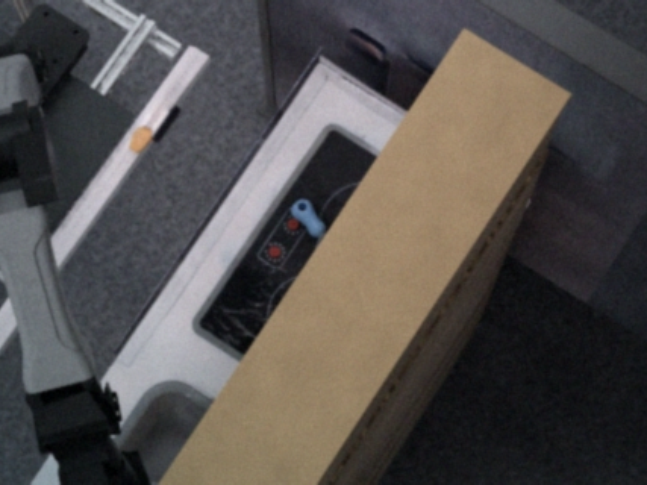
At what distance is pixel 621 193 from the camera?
230.2 cm

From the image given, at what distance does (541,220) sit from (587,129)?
0.43m

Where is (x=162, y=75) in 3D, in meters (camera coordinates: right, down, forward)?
(-0.234, -0.244, 2.921)

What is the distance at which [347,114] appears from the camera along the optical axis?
2.24 metres

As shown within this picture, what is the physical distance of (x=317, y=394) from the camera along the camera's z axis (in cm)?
173.0

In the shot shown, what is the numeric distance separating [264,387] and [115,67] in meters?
0.64

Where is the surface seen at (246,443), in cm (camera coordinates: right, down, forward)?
(-6.6, 17.2, 172.0)

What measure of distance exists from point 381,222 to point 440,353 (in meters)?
0.54

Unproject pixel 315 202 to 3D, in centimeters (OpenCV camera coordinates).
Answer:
(-0.8, -4.4, 221.4)

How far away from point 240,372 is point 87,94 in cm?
60.5

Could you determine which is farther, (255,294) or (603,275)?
(603,275)

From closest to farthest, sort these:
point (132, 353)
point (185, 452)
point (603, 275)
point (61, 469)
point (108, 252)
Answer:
1. point (185, 452)
2. point (61, 469)
3. point (132, 353)
4. point (603, 275)
5. point (108, 252)

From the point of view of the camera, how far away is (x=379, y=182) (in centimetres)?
177.2

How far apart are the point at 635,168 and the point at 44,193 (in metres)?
0.72

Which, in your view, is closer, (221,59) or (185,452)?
(185,452)

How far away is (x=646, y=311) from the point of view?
268.9 centimetres

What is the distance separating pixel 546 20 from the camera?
6.613ft

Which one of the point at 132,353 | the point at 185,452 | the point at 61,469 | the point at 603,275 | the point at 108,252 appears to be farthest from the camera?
the point at 108,252

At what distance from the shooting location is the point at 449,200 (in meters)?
1.77

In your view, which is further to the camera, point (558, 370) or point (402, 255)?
point (558, 370)

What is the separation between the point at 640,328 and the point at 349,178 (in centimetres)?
72.3

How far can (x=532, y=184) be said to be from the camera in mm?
1991

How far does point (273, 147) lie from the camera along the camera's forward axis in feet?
7.32
